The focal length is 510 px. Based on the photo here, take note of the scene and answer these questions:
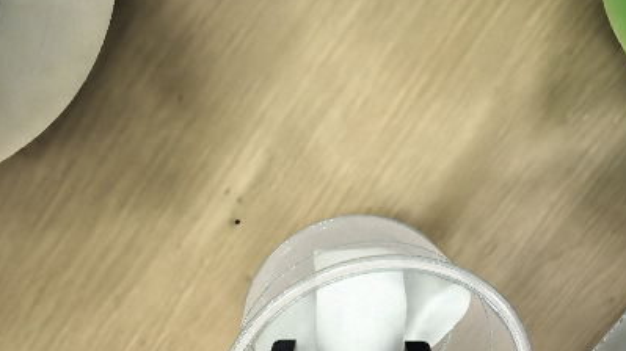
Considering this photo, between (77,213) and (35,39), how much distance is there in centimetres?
8.8

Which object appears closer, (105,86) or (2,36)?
(2,36)

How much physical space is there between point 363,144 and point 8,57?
0.11 meters

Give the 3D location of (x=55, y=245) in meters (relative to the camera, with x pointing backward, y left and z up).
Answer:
(-0.185, 0.090, -0.025)

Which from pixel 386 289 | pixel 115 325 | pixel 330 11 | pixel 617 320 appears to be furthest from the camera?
pixel 617 320

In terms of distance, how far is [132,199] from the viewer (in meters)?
0.18

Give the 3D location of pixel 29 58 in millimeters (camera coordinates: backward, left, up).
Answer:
(-111, 58, 24)

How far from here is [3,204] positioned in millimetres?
180

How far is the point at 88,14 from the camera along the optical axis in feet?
0.45

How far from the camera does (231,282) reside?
195 millimetres

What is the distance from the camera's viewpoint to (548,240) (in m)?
0.20

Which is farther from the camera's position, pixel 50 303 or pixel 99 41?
pixel 50 303

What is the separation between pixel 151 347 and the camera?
199 millimetres

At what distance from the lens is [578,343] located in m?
0.22

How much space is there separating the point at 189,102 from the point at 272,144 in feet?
0.10

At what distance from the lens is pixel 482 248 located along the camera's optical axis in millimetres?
201

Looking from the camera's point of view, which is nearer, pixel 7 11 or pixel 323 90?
pixel 7 11

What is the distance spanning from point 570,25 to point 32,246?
205 millimetres

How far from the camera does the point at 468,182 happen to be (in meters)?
0.19

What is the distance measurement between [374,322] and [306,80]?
0.276ft

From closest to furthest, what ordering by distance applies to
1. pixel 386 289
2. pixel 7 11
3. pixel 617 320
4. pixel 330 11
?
pixel 7 11, pixel 386 289, pixel 330 11, pixel 617 320

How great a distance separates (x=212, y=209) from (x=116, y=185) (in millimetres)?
33

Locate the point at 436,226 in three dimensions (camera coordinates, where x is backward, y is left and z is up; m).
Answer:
(-0.197, -0.048, -0.020)
